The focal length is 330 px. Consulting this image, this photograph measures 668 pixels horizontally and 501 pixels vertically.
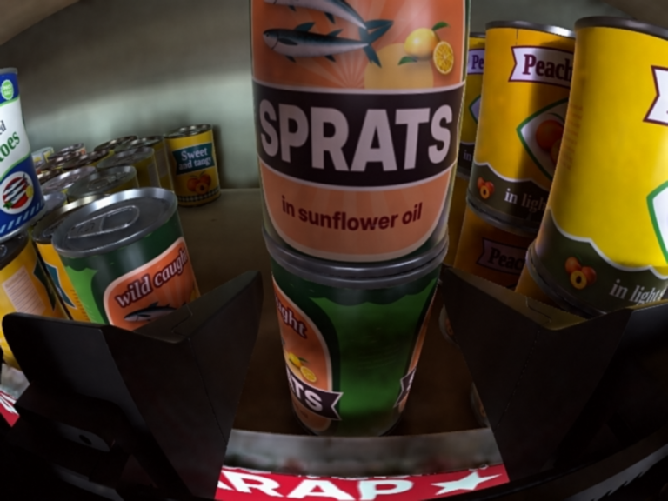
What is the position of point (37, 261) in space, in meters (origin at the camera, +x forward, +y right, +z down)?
(0.123, -0.156, 0.006)

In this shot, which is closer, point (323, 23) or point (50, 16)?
point (323, 23)

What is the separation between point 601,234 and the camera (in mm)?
65

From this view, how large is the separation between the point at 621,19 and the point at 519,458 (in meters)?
0.11

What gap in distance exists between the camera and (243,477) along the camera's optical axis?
0.280ft

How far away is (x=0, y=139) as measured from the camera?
9.4cm

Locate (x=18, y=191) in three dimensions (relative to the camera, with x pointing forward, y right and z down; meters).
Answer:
(0.112, -0.164, -0.031)

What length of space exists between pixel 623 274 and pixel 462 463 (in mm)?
73

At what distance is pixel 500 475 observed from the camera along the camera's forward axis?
0.09 metres

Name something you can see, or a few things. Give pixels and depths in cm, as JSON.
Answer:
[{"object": "yellow can", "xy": [197, 154], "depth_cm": 29.6}]

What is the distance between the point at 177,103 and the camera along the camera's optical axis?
0.31 metres

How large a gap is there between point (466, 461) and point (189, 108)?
0.38 m

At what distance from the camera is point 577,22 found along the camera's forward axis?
5.6cm

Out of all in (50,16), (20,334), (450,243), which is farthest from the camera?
(50,16)

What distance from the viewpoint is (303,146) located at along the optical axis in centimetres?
6.0

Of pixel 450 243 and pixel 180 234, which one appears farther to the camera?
pixel 450 243

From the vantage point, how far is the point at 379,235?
67 mm

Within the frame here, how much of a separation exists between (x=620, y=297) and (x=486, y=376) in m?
0.04
